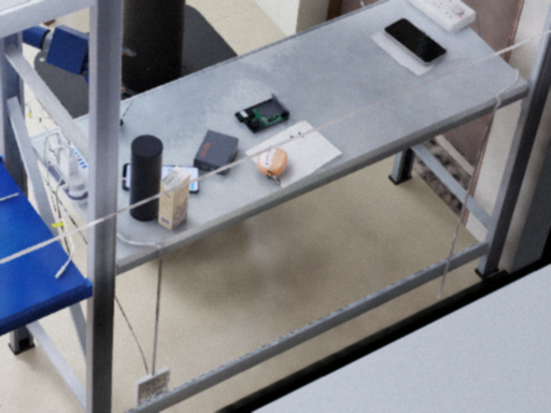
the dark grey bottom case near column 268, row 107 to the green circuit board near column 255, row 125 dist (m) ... 0.09
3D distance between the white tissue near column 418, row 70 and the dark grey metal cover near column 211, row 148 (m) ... 0.57
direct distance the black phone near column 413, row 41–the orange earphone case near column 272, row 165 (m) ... 0.56
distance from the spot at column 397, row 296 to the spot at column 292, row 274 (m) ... 0.31
